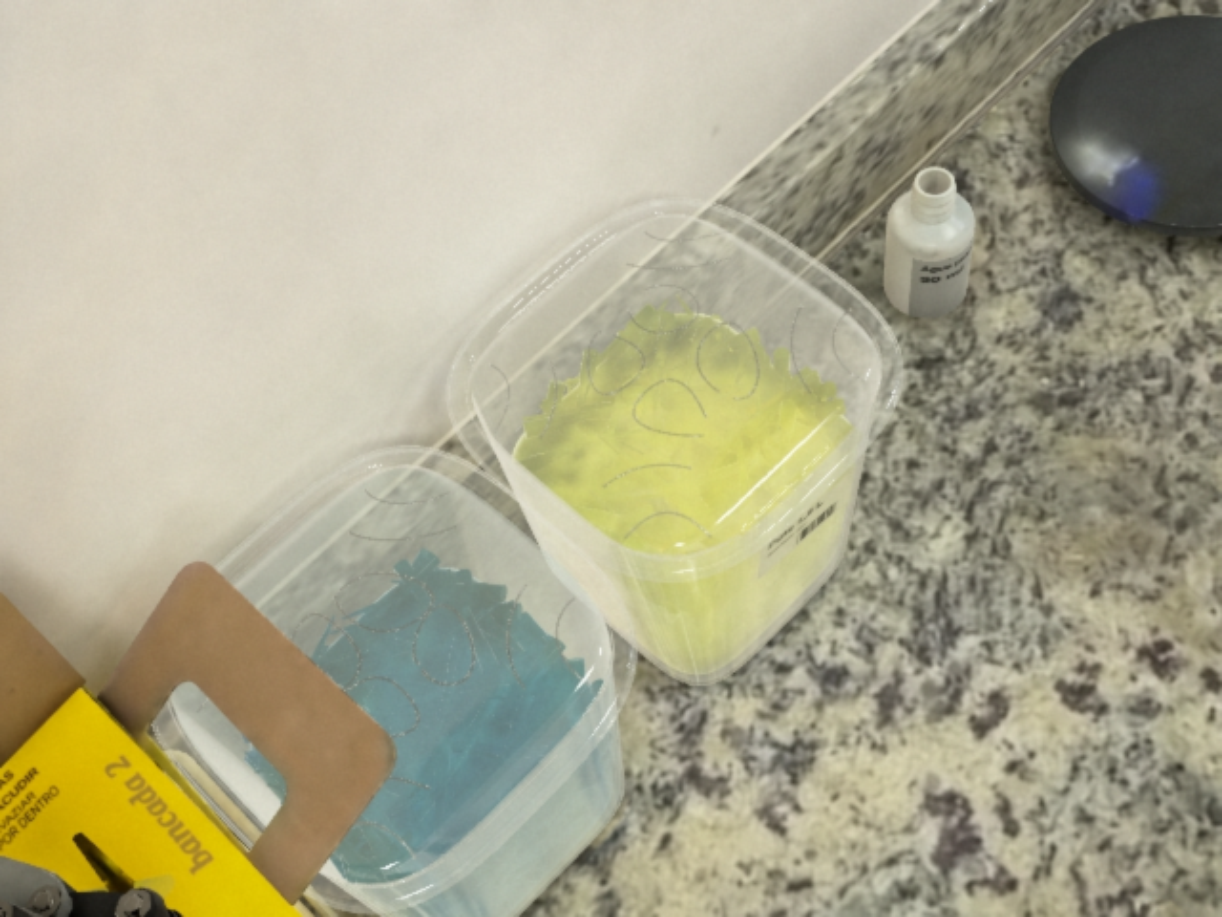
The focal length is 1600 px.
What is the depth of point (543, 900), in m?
0.62
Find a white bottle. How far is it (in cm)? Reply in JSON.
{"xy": [919, 266], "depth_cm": 70.5}
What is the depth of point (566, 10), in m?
0.54
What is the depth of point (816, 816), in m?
0.62
